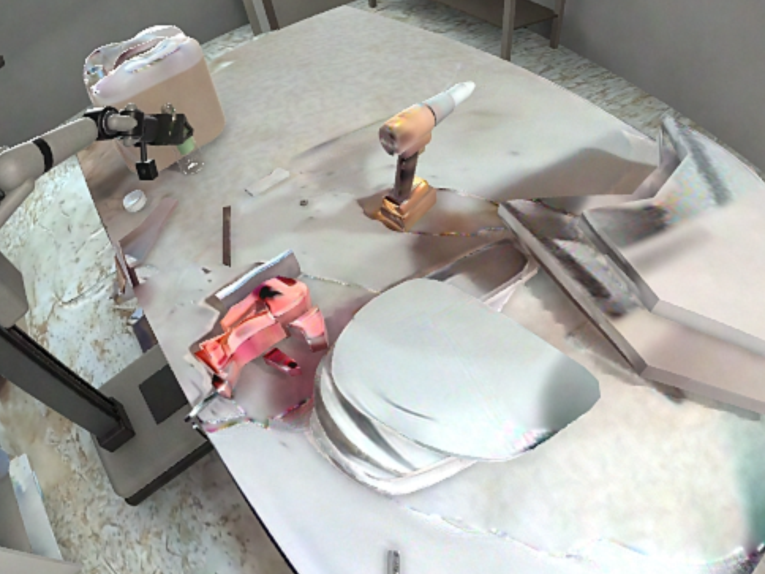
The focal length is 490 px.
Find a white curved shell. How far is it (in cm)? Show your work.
Location: (416, 362)
Opposite edges: (354, 317), (553, 436)
Span in the image = √((553 − 354)² + (436 − 317)²) = 232 px
True span ≈ 33.8 cm
Depth = focal length × true span / span in the image = 490 × 33.8 / 232 = 71.4 cm
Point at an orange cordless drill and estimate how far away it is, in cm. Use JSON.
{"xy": [402, 133], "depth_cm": 71.8}
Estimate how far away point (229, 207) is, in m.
0.973
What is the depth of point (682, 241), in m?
0.714
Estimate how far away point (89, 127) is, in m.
0.674
